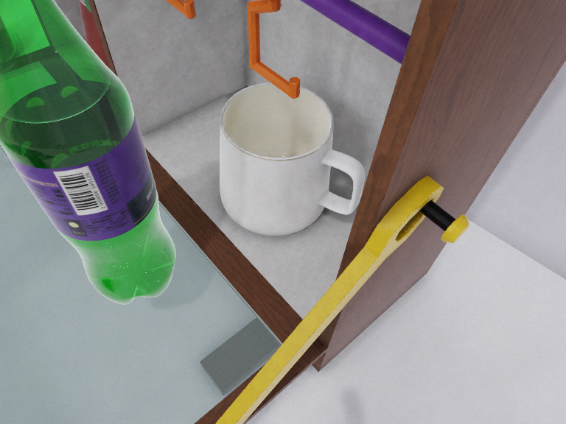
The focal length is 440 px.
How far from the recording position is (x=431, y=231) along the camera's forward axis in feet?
0.943

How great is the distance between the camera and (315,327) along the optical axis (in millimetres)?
203

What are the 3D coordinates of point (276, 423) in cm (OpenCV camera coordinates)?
(-0.5, 16.2, 33.4)

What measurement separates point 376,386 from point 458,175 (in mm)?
202

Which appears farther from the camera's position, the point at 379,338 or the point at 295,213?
the point at 379,338

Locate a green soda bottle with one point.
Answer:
(60, 163)

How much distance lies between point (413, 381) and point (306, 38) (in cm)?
29.6

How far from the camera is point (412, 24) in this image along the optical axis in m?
0.278

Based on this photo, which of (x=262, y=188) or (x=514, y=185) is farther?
(x=514, y=185)

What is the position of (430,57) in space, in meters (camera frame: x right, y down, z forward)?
(0.041, -0.043, 0.121)

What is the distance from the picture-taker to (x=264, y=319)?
1.051ft

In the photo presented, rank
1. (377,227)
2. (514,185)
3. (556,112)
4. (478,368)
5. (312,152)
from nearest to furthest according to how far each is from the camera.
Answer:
(377,227) → (312,152) → (556,112) → (478,368) → (514,185)

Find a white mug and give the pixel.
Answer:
(293, 177)

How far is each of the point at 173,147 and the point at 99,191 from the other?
0.694 feet

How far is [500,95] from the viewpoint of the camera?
7.34 inches

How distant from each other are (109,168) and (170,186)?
184 mm

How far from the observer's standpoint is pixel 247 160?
301 mm

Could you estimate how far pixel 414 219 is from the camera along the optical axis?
20.1cm

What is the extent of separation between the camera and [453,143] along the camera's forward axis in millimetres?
186

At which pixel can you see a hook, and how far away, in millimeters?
[291, 90], 235 millimeters
